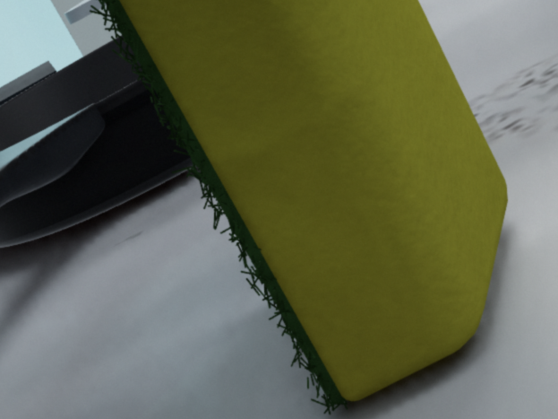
<question>What's the camera depth reading for the yellow green sponge near column 295, row 160? (in cm) Number only.</question>
<answer>17</answer>
<question>Let me know the depth of pixel column 78, row 113. (in cm) Number only.</question>
<answer>39</answer>
<question>distance from pixel column 76, row 162 to the yellow green sponge near column 295, row 160? (in cm) Number only.</question>
<answer>23</answer>
<question>Which has the larger depth value, pixel column 17, row 162 or pixel column 368, row 301?</question>
<answer>pixel column 17, row 162</answer>
<question>Would you say pixel column 90, row 217 or pixel column 323, row 343 is farther from the camera?</question>
<answer>pixel column 90, row 217</answer>
<question>what depth is pixel column 147, row 187 at
(in cm) Number only.</question>
<answer>41</answer>
<question>How far does pixel column 76, row 162 lie from the point of view of this shot? (in cm) Number only.</question>
<answer>39</answer>
<question>dist pixel column 147, row 187 to pixel column 78, row 113? (in cm) Number only.</question>
<answer>4</answer>
